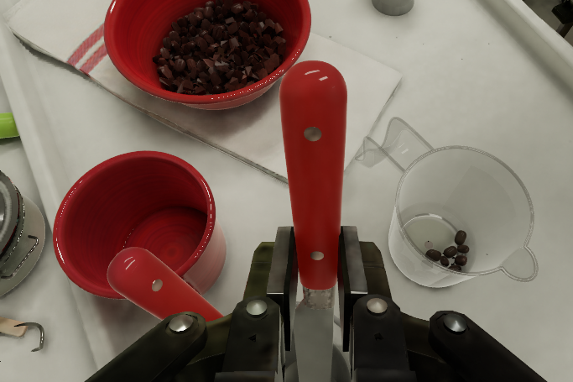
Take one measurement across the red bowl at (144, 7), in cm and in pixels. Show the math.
Actual size ≈ 16.4 cm
Edges: (112, 0), (302, 52)
Size in pixels = √((302 − 112)² + (52 − 0)²) = 197 px
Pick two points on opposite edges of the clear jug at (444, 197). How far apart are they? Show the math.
Actual size ≈ 8.7 cm
Edges: (442, 146), (450, 285)
Size in pixels = √((450 − 442)² + (285 − 146)²) = 139 px
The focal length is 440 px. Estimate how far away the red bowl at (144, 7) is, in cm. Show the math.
Distance from the camera = focal length × actual size / size in pixels = 440 × 16.4 / 197 = 36.6 cm
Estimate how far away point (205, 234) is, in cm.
25.3
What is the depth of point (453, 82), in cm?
40.3
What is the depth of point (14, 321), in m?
0.307
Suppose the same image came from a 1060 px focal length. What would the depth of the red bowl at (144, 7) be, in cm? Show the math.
Distance from the camera = focal length × actual size / size in pixels = 1060 × 16.4 / 197 = 88.2 cm
